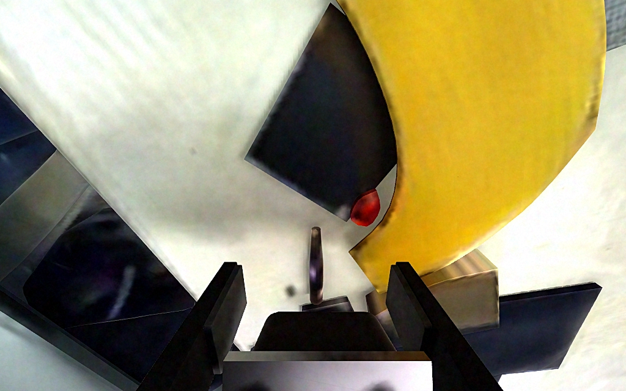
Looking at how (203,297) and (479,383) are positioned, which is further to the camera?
(203,297)

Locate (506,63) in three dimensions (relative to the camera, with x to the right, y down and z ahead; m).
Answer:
(0.086, -0.059, 0.094)

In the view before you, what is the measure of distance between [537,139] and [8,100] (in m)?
0.77

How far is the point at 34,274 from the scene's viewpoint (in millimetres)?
547

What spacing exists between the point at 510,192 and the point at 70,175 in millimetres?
774

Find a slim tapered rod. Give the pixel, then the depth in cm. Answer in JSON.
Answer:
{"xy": [316, 284], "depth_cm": 16.1}

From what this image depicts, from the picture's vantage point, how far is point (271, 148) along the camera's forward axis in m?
0.12

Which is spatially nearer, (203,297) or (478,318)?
(203,297)

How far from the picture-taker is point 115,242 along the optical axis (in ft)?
1.89

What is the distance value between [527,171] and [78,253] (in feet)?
2.80

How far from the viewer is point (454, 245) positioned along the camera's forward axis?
0.458ft

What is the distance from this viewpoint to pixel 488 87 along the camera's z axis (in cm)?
9.8

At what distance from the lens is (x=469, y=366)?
0.07 m

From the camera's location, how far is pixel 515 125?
0.340ft

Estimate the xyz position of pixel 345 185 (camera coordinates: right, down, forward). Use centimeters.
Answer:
(2.0, -0.6, 13.2)

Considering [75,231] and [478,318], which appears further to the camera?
[75,231]

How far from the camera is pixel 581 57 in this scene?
9.3 centimetres
